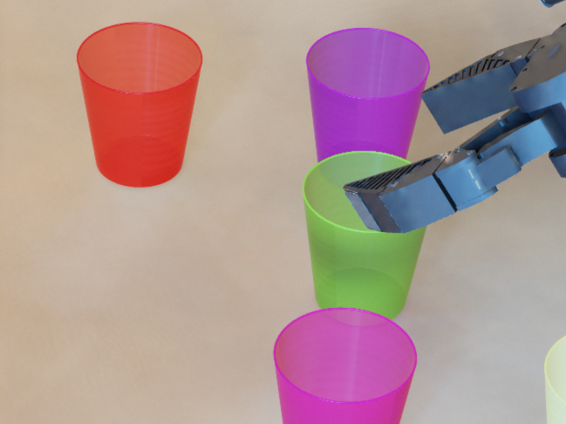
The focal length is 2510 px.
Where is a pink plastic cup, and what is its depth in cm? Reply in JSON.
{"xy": [365, 362], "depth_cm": 138.1}
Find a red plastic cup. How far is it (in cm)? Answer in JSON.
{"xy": [149, 134], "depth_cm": 153.2}
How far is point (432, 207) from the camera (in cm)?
129.3
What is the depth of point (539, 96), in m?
1.270
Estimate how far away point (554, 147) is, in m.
1.284
